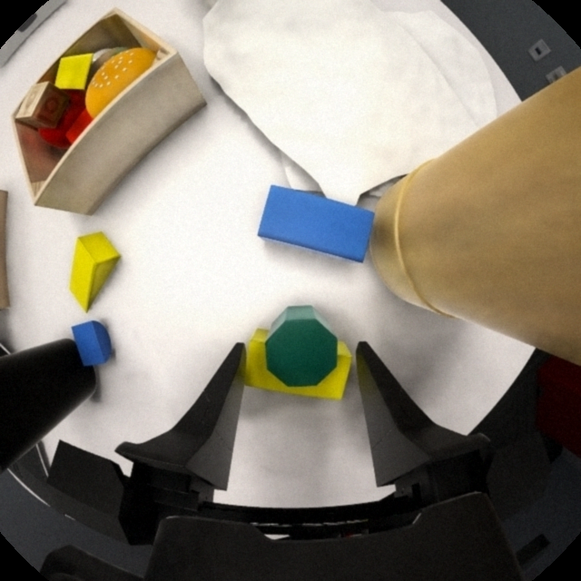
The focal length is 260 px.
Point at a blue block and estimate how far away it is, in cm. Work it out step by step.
Pixel: (292, 221)
Endpoints: (263, 211), (369, 238)
Size in pixels = √((369 - 263)² + (238 - 211)²) = 109 px
Real size ≈ 6.0 cm
Distance = focal length × real size / size in pixels = 260 × 6.0 / 109 = 14.3 cm
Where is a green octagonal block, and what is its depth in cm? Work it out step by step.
Pixel: (303, 333)
Endpoints: (265, 345), (337, 345)
Size in pixels = 337 - 265 = 72 px
Real size ≈ 3.8 cm
Distance = focal length × real size / size in pixels = 260 × 3.8 / 72 = 13.7 cm
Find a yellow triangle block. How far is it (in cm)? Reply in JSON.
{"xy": [84, 282], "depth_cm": 15.8}
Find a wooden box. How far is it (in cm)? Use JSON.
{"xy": [71, 173], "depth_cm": 11.3}
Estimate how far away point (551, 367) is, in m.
0.85
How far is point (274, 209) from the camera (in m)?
0.14
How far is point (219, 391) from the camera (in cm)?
9.9
